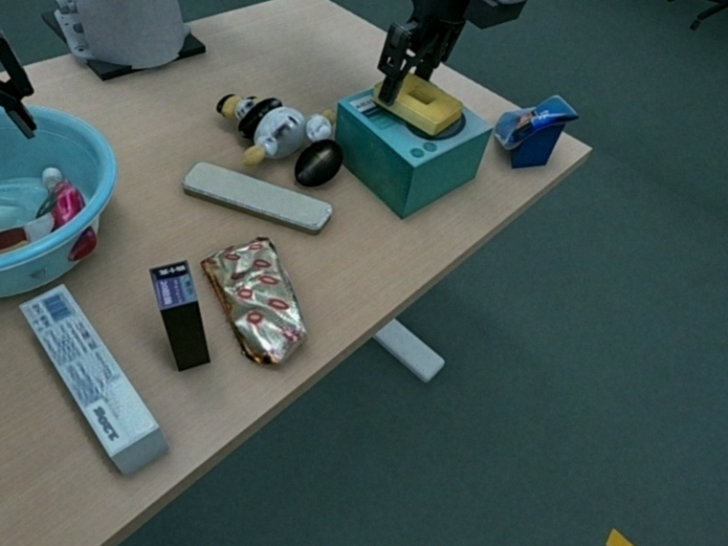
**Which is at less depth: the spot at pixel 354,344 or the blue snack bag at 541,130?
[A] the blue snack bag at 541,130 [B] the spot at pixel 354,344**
[B]

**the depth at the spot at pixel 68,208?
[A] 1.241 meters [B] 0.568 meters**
[B]

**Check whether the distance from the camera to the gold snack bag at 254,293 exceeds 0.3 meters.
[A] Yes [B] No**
[A]

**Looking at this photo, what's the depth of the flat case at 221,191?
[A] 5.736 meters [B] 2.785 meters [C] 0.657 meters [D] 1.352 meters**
[C]

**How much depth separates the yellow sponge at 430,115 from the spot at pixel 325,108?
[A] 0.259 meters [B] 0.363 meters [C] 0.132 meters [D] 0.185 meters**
[D]

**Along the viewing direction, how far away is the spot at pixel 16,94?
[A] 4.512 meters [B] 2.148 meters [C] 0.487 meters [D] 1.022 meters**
[C]

